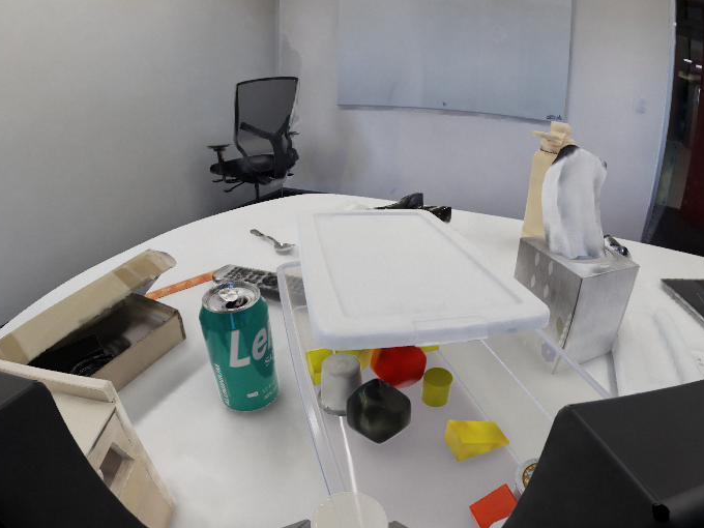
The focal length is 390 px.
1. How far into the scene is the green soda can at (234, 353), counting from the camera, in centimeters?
It's about 32.7 cm away.
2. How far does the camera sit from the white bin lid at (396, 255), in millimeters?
Around 421 mm.
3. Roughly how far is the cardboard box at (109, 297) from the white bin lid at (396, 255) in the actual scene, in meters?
Somewhere around 0.312 m.
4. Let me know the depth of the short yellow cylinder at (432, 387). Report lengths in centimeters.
The camera is 35.8 cm from the short yellow cylinder at (432, 387).
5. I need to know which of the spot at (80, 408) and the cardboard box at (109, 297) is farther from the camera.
It's the cardboard box at (109, 297).
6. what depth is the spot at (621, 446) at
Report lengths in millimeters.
Depth: 14 mm.
